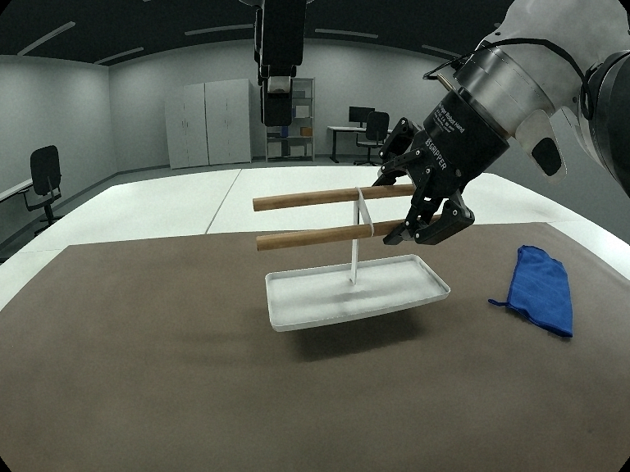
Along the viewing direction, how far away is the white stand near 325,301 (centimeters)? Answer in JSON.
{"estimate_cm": 32.9}

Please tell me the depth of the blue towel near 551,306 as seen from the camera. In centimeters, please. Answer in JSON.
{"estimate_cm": 33.5}

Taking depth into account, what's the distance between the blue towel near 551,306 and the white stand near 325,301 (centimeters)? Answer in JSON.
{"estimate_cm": 42.1}

